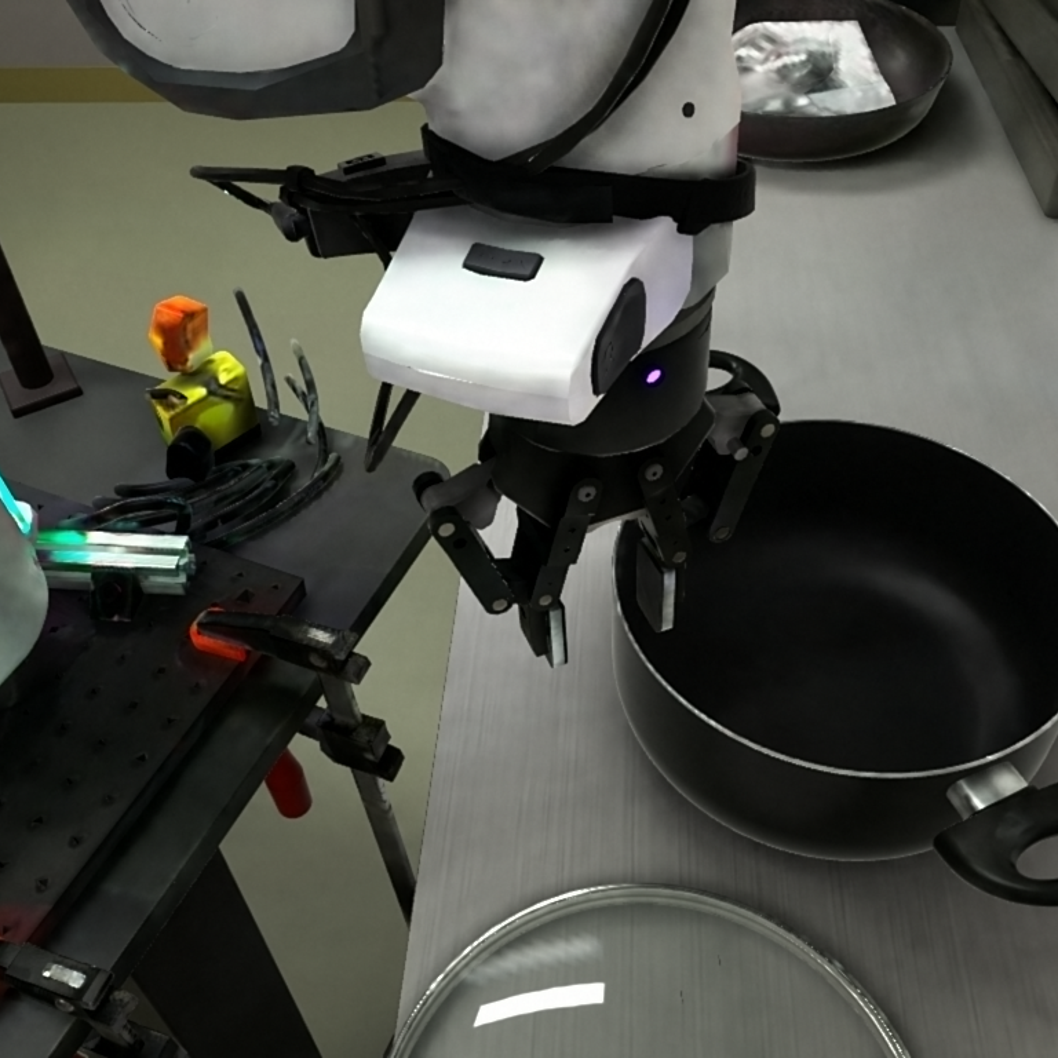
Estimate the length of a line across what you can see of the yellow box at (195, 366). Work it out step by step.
True size: about 11.1 cm
Edges: (180, 296), (216, 462)
Apparent size = sqrt((216 - 180)^2 + (462 - 296)^2) = 170 px
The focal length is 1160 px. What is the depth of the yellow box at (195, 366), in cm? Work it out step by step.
Depth = focal length * true size / apparent size = 1160 * 11.1 / 170 = 75.7 cm
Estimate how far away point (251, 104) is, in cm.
29.4
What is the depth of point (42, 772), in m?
0.605
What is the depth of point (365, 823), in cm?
165.1
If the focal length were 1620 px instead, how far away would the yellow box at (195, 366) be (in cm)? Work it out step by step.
Depth = focal length * true size / apparent size = 1620 * 11.1 / 170 = 105.8 cm
